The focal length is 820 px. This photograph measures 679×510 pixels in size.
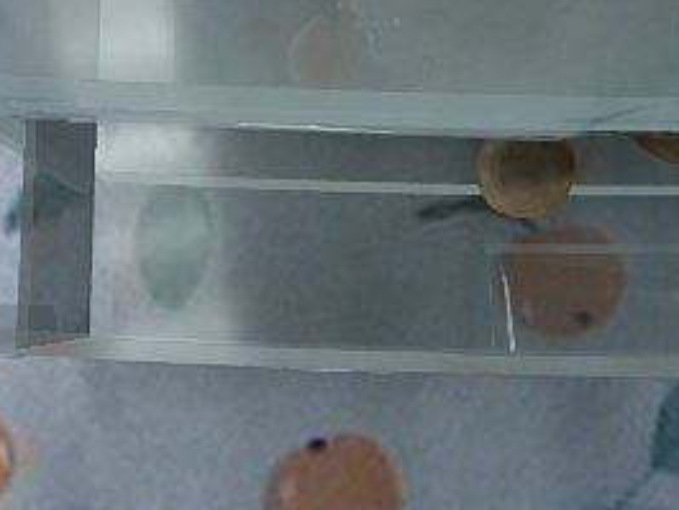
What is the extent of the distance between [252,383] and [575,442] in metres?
0.062

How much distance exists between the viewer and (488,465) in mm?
162

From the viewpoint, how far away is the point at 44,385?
0.154 meters

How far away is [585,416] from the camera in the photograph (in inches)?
6.48

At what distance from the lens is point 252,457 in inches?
6.20

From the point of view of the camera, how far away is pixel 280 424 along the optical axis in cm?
15.9

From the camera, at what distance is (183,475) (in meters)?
0.156

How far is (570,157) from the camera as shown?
0.140 metres

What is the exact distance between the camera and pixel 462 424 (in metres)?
0.162

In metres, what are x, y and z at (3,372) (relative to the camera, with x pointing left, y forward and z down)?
(0.064, 0.154, 0.023)

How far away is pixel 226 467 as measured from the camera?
15.7 cm

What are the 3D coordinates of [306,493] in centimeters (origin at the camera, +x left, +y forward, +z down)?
(0.7, 15.8, 4.5)

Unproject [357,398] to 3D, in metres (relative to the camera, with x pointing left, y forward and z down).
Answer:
(-0.003, 0.160, 0.027)
